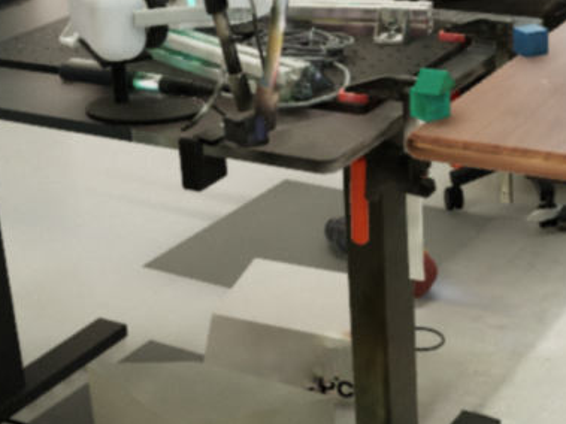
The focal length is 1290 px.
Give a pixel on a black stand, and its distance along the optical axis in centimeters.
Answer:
[139,109], 149.5 centimeters

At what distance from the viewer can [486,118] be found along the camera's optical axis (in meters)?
1.280

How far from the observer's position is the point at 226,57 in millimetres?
1319

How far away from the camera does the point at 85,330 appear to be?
245.9cm

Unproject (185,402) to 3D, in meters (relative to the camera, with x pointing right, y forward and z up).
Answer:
(-0.146, 1.948, -0.287)

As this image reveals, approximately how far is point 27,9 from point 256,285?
0.678 m

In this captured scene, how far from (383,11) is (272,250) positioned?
1199 mm

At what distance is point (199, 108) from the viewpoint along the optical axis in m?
1.487

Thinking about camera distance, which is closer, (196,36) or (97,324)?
(196,36)

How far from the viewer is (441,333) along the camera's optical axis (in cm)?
241.2

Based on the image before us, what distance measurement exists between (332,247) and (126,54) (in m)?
1.438

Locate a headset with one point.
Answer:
[118, 18]

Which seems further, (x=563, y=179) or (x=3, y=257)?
(x=3, y=257)

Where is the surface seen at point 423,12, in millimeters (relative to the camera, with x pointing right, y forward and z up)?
(183, 1673, 260)

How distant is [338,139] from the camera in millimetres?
1383

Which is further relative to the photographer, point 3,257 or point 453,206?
point 453,206

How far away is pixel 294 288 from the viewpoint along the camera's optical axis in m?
2.355

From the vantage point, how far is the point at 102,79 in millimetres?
1599

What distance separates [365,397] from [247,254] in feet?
3.546
